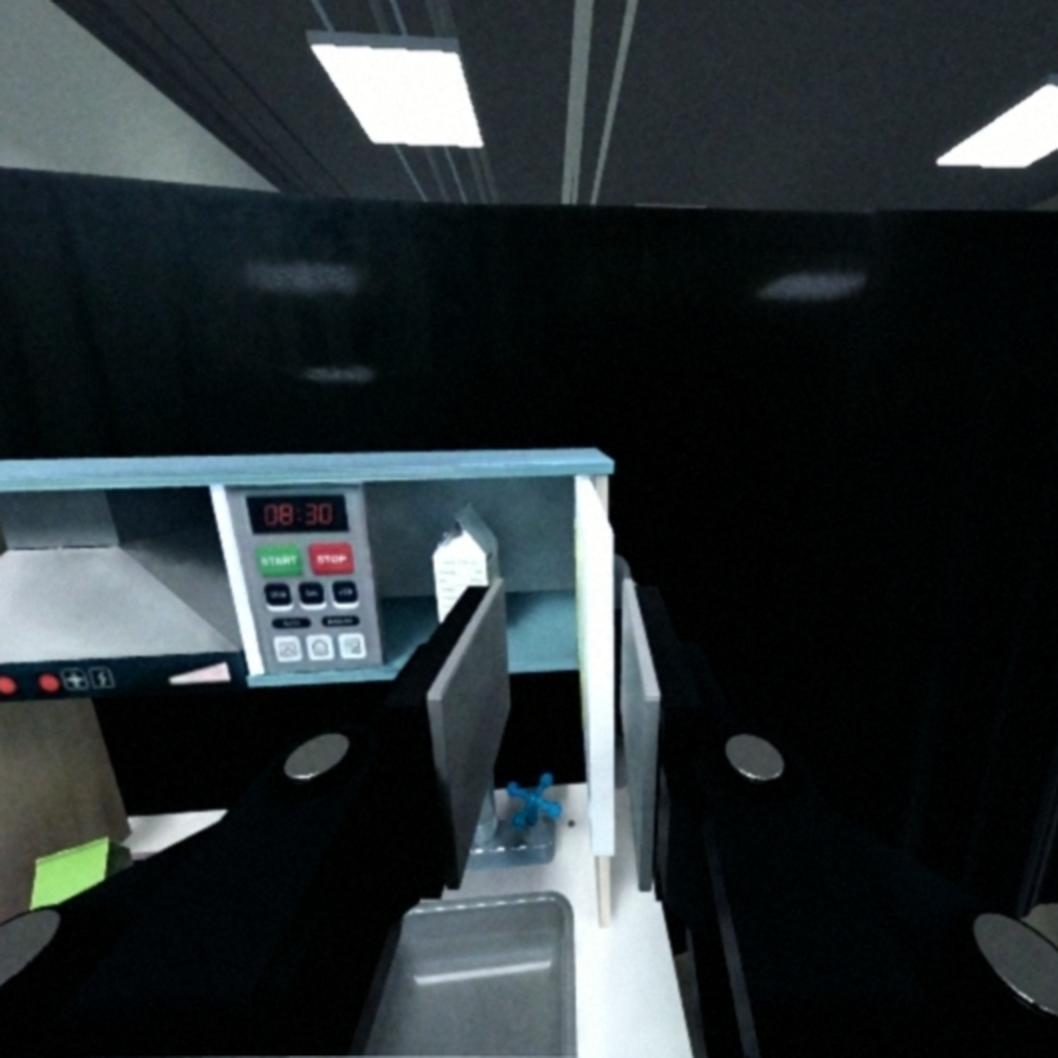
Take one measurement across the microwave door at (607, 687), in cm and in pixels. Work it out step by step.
Actual size ≈ 13.1 cm
Edge pixels: (603, 512), (612, 855)
Size in the image = √((612 − 603)² + (855 − 512)²) = 343 px
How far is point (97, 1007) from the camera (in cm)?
2.7
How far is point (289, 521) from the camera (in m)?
0.25
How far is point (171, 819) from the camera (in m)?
0.44
